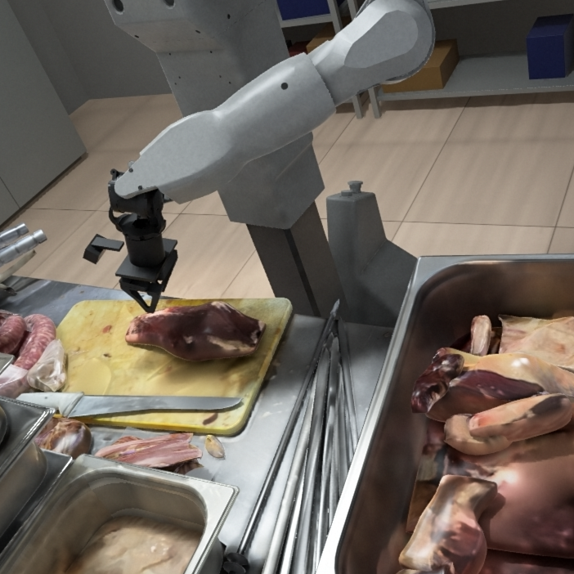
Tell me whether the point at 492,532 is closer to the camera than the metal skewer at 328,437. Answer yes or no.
yes

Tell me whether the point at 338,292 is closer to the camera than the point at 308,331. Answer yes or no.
no

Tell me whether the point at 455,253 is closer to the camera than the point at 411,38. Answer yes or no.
no

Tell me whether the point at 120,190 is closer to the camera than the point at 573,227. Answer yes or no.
yes

